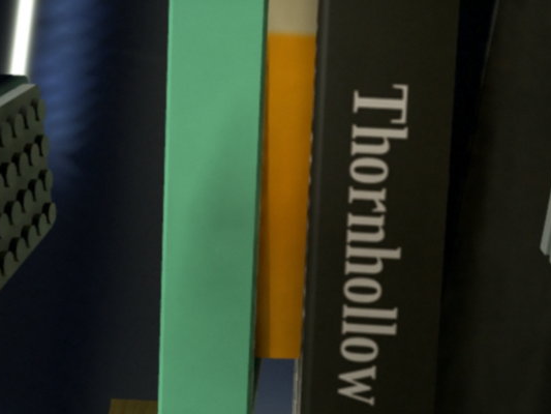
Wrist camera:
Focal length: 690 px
Input: Between the spot at pixel 524,67 and the spot at pixel 194,368, which is further from where the shot was taken?
Output: the spot at pixel 524,67
Input: How far off is the spot at pixel 408,382 from whoever took this picture?
Output: about 5 inches
Input: Say the depth of the spot at pixel 430,326.
Output: about 5 inches
Input: Is the spot at pixel 422,386 in excess of 2 inches from the lens? Yes or no?
Output: yes
Input: Give an estimate of the distance between the spot at pixel 194,368 and the spot at pixel 434,201.
Output: about 2 inches
